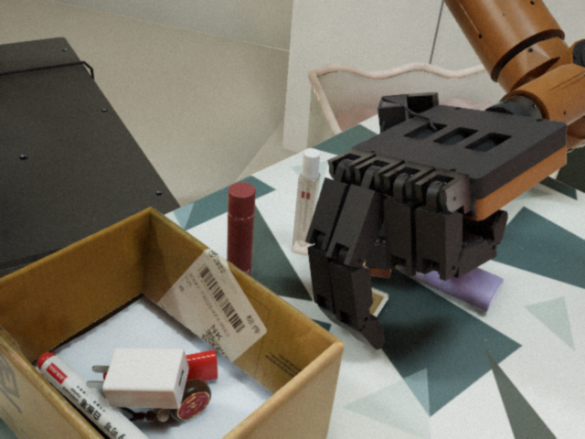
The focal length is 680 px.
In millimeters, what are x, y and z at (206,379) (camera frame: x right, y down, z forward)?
(-64, 117, 500)

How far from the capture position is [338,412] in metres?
0.511

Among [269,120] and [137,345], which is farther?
[269,120]

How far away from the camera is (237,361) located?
501 millimetres

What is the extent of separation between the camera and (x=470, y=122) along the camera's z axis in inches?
21.94

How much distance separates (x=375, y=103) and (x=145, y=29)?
4.003 feet

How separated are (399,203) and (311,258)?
0.094 meters

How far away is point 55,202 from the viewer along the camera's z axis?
0.843m

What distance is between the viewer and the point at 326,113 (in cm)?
116.0

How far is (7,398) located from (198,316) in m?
0.142

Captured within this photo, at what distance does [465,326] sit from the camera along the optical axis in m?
0.593

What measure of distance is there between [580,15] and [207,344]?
1.130 metres

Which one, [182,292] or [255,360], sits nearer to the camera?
[255,360]

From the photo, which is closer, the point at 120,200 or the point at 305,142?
the point at 120,200

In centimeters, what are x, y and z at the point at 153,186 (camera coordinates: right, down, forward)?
(-18.2, -4.4, 88.7)

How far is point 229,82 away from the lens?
79.91 inches

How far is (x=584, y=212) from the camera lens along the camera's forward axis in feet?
2.438

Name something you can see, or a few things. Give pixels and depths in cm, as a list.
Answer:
- white marker (114, 418): 44.8 cm
- white wall charger (161, 385): 43.9 cm
